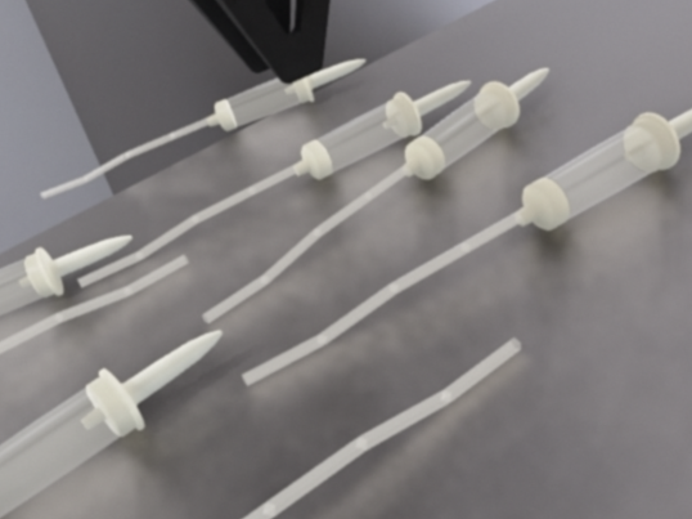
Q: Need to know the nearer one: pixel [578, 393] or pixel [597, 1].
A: pixel [578, 393]
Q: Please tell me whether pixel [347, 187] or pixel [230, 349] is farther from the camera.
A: pixel [347, 187]
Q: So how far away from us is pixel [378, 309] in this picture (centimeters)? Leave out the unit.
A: 22
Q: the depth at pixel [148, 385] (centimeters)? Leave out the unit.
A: 20
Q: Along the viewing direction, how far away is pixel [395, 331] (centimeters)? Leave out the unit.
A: 21
